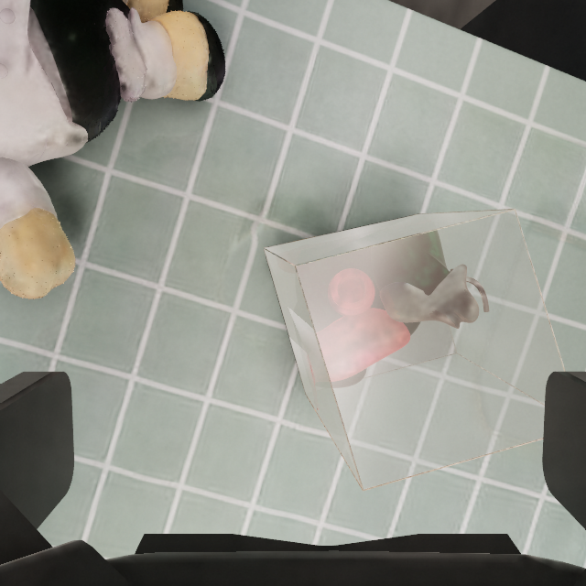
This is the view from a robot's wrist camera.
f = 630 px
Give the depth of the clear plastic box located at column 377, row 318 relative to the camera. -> Roughly 0.211 meters.
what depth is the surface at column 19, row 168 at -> Roughly 0.256 meters.
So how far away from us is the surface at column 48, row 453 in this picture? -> Roughly 0.102 meters.
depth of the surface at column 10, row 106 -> Roughly 0.235 meters.
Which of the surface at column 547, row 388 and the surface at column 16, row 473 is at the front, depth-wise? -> The surface at column 16, row 473.
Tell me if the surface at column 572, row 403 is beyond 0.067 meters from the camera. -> Yep.
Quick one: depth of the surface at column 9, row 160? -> Roughly 0.254 meters.
